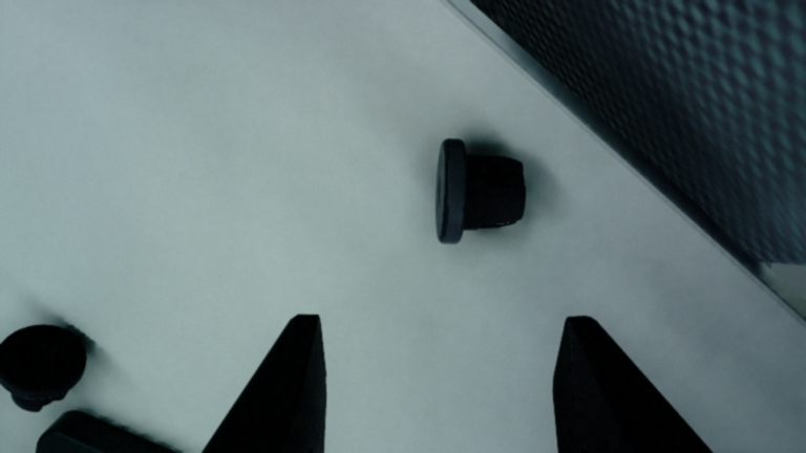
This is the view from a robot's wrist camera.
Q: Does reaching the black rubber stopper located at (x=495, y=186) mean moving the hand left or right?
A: Right
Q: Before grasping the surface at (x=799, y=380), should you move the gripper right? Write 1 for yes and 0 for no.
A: 1
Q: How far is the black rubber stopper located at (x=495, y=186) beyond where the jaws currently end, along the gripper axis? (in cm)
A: Around 4.0 cm
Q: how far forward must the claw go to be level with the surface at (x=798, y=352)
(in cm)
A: Around 2.5 cm
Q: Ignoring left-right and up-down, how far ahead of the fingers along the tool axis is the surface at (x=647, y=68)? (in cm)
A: Around 6.1 cm
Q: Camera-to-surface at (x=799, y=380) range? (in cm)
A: Around 13.5 cm
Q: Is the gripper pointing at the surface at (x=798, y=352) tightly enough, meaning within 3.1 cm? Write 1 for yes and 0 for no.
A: 0
